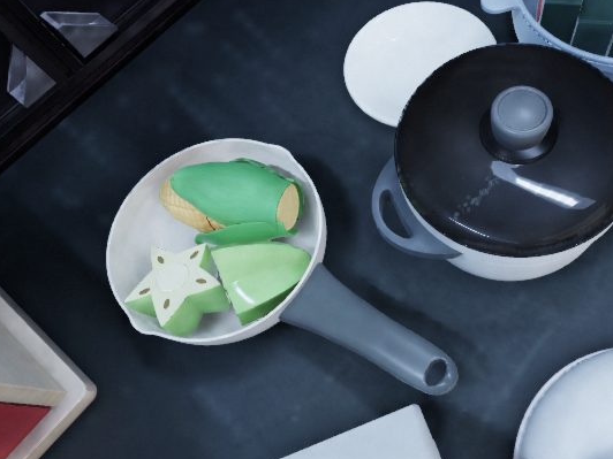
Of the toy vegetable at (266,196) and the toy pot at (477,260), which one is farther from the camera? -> That's the toy vegetable.
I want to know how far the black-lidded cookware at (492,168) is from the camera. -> I'd say 0.215 metres.
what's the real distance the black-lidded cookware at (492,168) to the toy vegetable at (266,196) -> 0.115 metres
